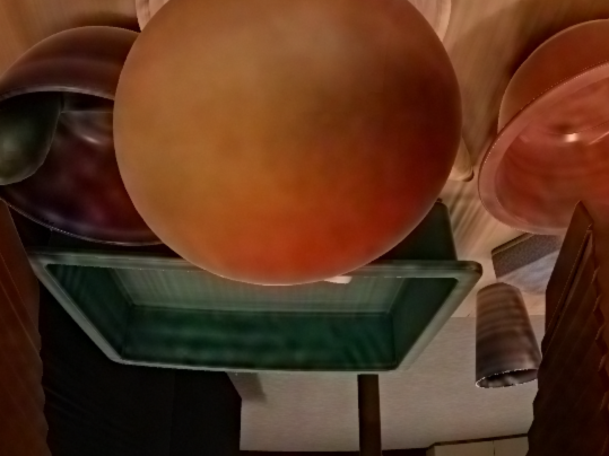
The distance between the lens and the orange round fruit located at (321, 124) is 85 mm.
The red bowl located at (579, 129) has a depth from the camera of 330 mm.
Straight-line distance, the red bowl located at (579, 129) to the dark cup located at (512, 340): 259 mm.
